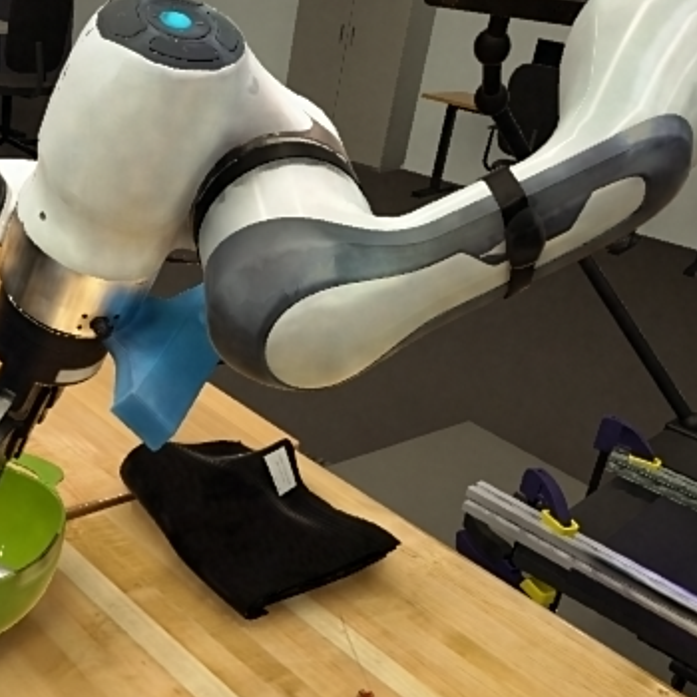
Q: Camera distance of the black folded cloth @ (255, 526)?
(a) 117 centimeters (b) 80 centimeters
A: b
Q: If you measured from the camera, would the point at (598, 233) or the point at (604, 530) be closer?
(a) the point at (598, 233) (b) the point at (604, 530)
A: a
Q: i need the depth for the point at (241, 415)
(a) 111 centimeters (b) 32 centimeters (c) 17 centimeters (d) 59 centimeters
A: a
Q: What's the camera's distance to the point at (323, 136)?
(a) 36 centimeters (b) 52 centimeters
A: b
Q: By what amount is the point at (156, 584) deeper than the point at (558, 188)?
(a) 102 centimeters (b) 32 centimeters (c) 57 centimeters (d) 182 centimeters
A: b
